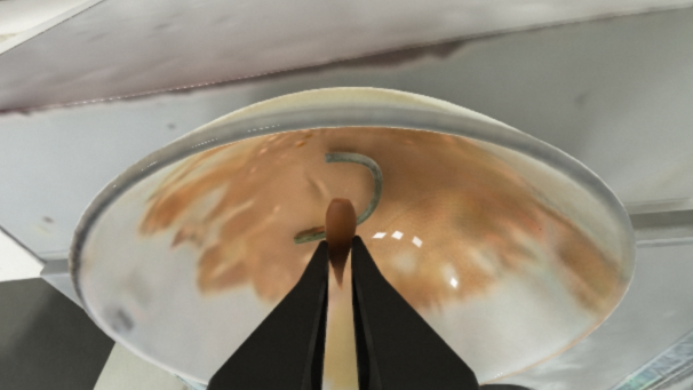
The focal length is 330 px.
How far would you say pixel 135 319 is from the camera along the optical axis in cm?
12.1

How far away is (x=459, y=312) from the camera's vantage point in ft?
0.547

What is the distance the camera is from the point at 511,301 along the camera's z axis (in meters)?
0.146

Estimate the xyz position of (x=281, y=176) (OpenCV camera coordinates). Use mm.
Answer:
(-31, -9, 156)

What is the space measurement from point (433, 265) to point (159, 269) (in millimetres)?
129

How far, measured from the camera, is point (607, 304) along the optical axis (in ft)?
0.344

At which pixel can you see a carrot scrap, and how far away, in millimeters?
(335,217), 125 millimeters

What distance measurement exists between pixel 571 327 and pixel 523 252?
0.030 meters

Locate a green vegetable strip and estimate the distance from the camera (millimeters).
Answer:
(343,157), 145 millimeters

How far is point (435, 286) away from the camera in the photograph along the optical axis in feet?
0.576

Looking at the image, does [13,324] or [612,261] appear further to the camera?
[13,324]

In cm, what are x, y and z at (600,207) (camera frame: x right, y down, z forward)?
(5.6, 0.3, 7.5)

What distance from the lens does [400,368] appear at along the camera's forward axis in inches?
2.65

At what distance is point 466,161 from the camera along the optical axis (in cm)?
12.8

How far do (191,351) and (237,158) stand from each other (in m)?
0.090

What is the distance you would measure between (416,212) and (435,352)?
0.341 ft

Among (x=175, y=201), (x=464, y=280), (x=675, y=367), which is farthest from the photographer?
(x=675, y=367)

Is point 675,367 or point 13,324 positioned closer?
point 675,367

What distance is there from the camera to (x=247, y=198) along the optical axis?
153mm
